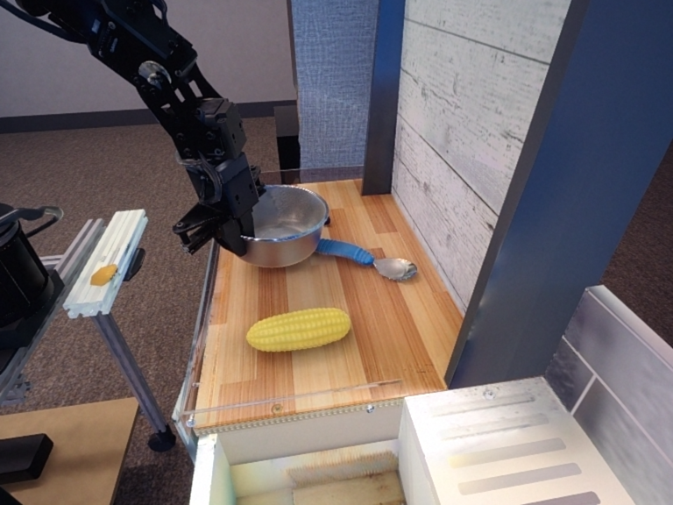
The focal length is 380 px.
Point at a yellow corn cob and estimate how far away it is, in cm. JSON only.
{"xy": [262, 336], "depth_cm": 31.8}
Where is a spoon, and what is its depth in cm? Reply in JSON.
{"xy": [393, 266], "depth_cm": 42.8}
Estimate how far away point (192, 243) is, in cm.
31.8
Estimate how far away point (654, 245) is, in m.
1.341
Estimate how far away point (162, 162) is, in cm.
201.5
